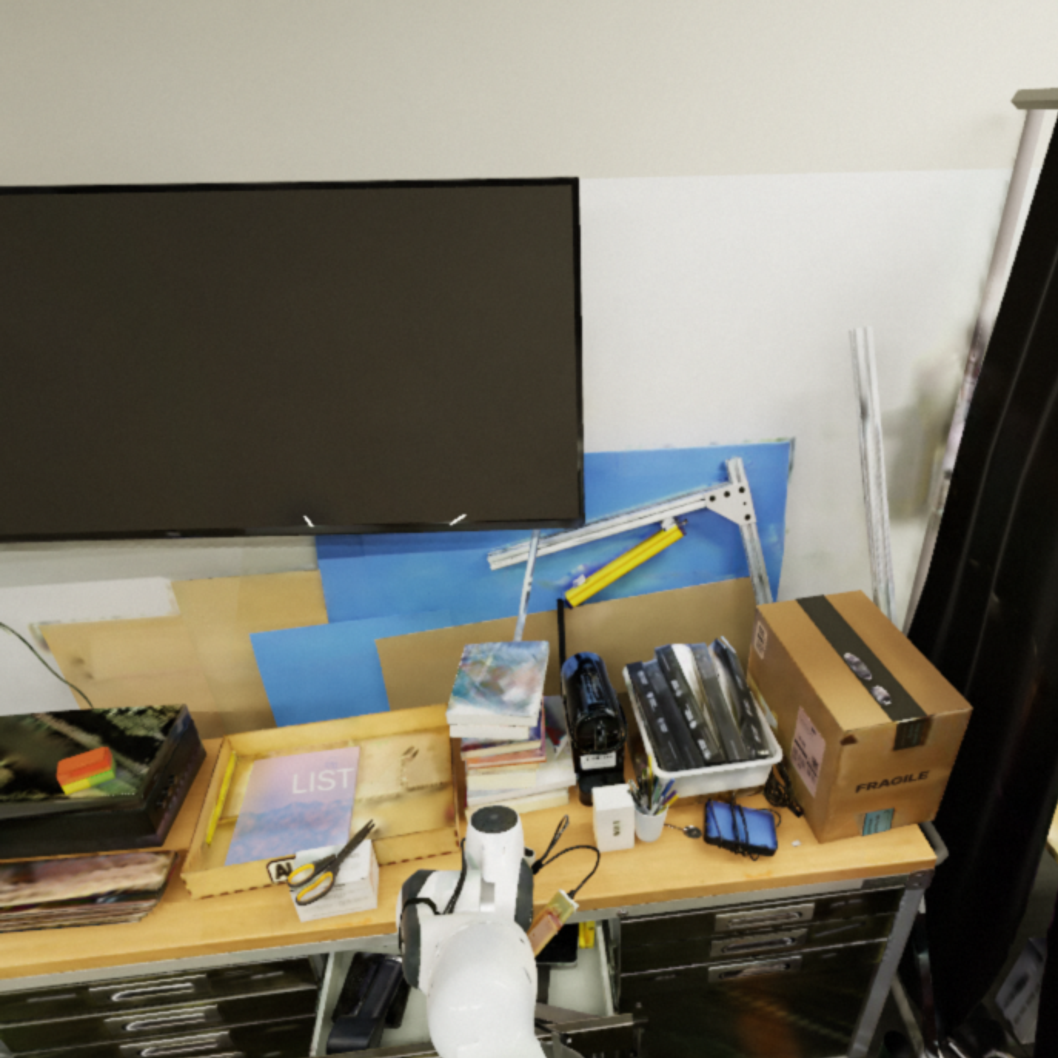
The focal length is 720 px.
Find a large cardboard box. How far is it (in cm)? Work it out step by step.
Position in the image: (852, 692)
Edges: (818, 596), (911, 823)
Size in the image = √((911 - 818)² + (823 - 596)²) = 245 px
Actual size ≈ 49.0 cm
Depth = focal length × actual size / size in the image = 720 × 49.0 / 245 = 144.0 cm
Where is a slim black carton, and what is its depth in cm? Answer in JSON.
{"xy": [656, 723], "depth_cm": 149.0}
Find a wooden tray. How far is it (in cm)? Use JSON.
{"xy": [418, 755], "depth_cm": 163.3}
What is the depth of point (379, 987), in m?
1.29
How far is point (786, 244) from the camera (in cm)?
159.8
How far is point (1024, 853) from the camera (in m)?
1.58
